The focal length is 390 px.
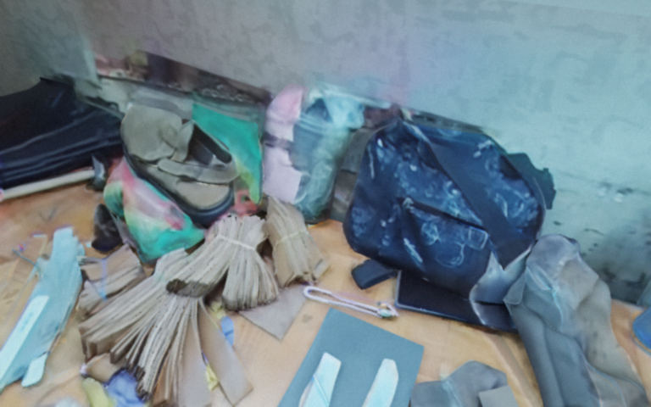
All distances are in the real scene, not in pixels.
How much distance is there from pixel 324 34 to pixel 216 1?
203 millimetres

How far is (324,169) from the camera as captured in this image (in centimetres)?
64.1

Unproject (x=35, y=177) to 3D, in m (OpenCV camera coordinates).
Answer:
(-0.549, -0.049, 0.731)

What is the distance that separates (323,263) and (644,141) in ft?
1.637

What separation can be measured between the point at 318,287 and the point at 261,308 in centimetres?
8.7

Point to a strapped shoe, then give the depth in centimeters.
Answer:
[194, 206], 62.6 centimeters

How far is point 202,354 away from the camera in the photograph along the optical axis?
0.497 metres

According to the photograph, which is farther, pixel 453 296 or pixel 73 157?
pixel 73 157

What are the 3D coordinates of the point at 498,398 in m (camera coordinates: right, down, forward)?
(0.200, 0.224, 0.445)

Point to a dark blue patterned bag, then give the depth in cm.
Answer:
(422,184), 56.0 cm

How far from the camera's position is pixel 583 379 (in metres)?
0.457

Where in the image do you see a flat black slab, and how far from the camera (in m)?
[436, 300], 0.552 m

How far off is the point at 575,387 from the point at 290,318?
360 millimetres

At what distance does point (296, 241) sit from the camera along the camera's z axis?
23.55 inches

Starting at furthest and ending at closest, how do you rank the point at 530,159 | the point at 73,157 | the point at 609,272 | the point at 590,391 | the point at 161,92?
the point at 161,92
the point at 73,157
the point at 609,272
the point at 530,159
the point at 590,391

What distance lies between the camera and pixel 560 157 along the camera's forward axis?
0.601 meters

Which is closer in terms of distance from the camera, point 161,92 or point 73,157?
point 73,157

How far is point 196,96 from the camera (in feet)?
2.652

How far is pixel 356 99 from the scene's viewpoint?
26.60 inches

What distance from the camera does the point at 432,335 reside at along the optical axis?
1.739ft
